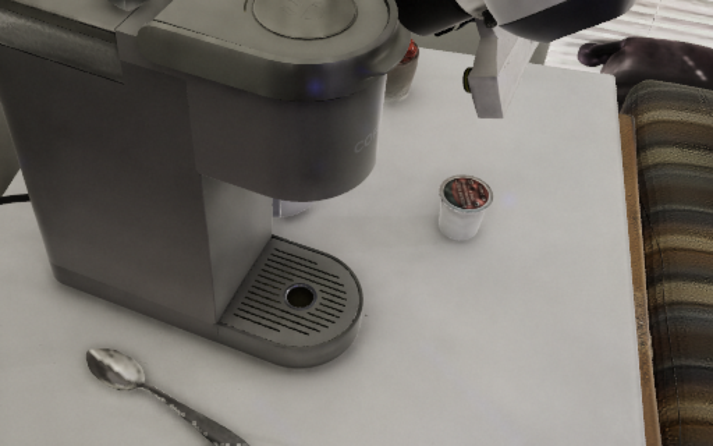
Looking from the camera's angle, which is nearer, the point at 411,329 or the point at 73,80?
the point at 73,80

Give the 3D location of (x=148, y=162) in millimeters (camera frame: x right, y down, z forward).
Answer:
(-141, -41, 567)

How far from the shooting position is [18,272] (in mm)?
736

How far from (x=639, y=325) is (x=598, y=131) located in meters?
0.237

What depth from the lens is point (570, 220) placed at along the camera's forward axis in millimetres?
821

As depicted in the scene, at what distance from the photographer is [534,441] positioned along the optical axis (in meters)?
0.654

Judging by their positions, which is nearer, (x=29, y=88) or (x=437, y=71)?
(x=29, y=88)

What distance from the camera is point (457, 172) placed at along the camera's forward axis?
85.9cm

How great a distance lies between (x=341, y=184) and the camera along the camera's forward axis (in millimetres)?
543

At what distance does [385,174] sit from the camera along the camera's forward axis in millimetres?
850

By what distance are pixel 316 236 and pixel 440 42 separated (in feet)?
2.501

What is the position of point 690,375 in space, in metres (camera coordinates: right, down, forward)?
(0.307, 0.140, 0.771)

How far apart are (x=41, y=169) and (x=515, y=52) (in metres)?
0.364

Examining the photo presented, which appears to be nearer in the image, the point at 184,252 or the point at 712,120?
the point at 184,252

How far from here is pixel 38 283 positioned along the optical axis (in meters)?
0.729

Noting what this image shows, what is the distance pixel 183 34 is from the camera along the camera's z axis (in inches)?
18.62

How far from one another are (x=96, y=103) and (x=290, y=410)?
27.8cm
